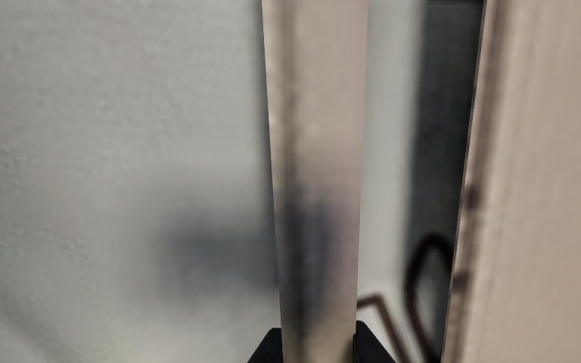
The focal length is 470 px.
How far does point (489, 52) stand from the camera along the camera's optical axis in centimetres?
7.5

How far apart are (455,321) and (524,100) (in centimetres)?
4.5

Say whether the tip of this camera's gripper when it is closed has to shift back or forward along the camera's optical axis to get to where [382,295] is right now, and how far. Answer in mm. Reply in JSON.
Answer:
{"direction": "forward", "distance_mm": 20}

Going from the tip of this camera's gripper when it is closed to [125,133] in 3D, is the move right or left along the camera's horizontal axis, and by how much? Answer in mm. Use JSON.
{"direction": "left", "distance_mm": 46}

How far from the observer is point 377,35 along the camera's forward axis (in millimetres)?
104

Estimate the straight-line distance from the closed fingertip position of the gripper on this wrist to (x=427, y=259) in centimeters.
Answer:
3.8

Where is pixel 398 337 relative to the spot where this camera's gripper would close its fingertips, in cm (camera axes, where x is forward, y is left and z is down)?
(2.5, -2.5, 0.6)

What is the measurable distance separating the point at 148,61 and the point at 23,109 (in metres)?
0.033

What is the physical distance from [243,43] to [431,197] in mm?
59

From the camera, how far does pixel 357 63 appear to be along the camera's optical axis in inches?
3.00

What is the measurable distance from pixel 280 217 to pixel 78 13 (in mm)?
65

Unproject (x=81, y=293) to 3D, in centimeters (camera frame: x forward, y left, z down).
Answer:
(13.1, 5.8, 3.1)

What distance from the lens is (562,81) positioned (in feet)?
0.250

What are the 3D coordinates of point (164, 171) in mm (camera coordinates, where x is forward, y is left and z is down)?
(117, 31, -3)

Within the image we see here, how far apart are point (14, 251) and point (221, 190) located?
6.0cm

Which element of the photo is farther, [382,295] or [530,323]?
[382,295]

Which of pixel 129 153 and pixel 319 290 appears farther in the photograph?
pixel 129 153

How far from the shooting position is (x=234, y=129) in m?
0.113

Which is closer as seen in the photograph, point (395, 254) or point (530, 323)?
point (530, 323)

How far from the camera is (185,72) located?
0.108 metres

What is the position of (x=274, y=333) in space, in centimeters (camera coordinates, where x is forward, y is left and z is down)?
(10.3, 0.3, 3.3)

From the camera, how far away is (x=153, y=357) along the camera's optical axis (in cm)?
13.9

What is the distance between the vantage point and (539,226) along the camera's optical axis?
3.38 inches

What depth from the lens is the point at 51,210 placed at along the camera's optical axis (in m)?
0.122
